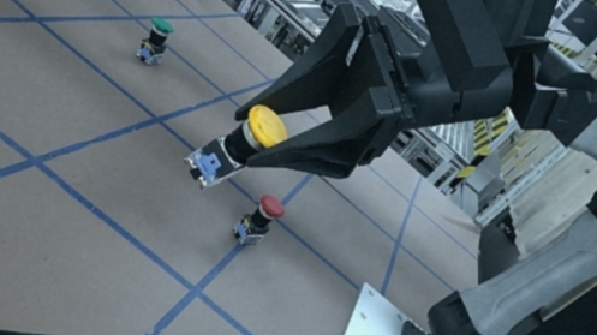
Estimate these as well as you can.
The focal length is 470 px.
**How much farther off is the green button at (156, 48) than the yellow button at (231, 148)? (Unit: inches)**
20.9

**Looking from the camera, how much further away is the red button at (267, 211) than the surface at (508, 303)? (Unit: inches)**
4.6

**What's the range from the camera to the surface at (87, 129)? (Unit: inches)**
27.3

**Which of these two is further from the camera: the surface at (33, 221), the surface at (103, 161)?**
surface at (103, 161)

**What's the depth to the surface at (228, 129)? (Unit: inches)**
36.4

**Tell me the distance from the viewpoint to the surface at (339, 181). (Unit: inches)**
40.9

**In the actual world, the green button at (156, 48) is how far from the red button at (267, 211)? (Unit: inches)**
16.7

